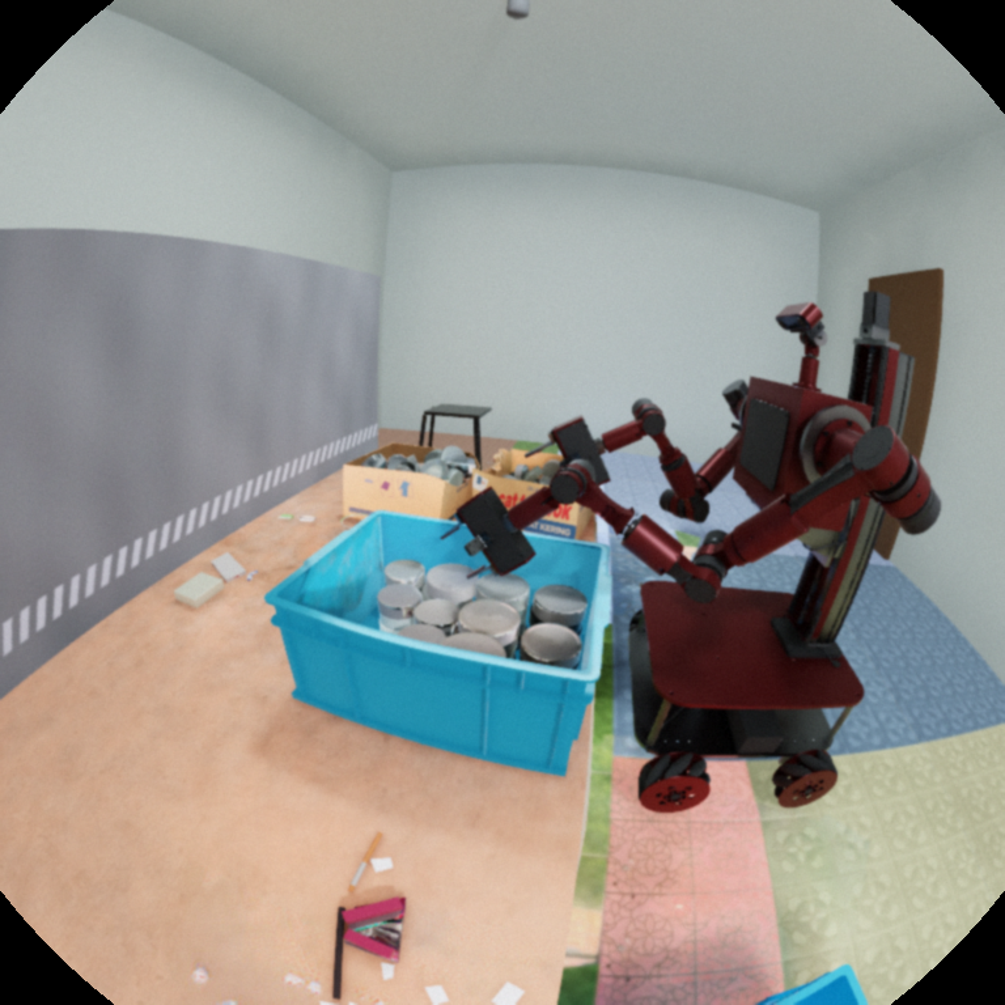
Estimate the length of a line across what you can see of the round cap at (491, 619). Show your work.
Physical span ≈ 11.6 cm
Opposite edges: (460, 610), (519, 628)
Span in pixels = √((519 - 460)² + (628 - 610)²) = 62 px
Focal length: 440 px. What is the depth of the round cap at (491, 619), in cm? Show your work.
Depth = focal length · physical span / span in pixels = 440 · 11.6 / 62 = 82.3 cm
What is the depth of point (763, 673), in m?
0.88
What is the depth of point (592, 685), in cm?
59.1
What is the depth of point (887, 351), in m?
0.65
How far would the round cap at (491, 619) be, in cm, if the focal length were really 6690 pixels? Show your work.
Depth = focal length · physical span / span in pixels = 6690 · 11.6 / 62 = 1251.7 cm
